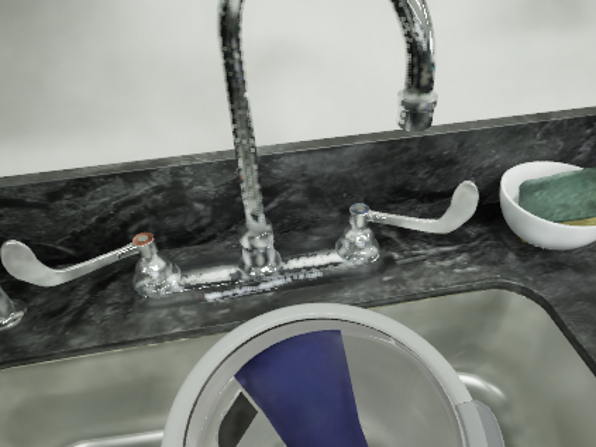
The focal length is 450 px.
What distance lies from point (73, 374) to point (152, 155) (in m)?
0.216

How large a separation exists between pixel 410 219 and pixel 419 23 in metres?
0.202

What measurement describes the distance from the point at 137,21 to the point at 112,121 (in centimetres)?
9.1

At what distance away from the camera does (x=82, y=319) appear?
0.421 meters

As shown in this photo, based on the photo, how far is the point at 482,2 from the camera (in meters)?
0.400

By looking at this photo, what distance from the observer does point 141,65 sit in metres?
0.386

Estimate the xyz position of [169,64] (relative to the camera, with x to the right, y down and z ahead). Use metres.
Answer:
(-0.108, -0.134, 0.389)

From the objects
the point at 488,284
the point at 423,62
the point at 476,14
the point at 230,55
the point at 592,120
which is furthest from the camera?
the point at 592,120

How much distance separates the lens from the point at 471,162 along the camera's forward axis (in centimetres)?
48.7

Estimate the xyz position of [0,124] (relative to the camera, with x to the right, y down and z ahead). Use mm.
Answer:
(-255, -84, 396)

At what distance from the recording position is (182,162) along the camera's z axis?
431mm

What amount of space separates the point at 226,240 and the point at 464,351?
293 millimetres

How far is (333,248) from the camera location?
0.458 m

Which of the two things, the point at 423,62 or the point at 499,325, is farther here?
the point at 499,325

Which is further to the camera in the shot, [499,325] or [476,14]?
[499,325]

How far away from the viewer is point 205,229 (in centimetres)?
48.3

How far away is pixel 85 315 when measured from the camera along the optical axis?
42.5 cm

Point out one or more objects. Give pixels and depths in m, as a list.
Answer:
- faucet handle (16, 264): 0.342 m
- white bowl (551, 236): 0.428 m
